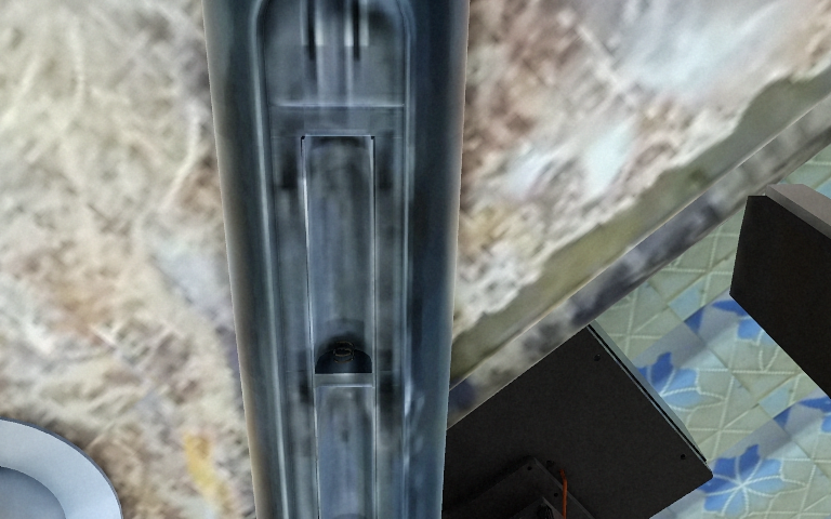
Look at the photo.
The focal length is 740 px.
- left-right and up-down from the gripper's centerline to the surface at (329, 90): left by 0.7cm / up by 0.8cm
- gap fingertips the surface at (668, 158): 8.4cm
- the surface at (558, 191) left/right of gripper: right
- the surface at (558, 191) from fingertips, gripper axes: right by 3.6cm / down by 1.5cm / forward by 6.2cm
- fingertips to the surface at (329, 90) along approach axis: 5.0cm
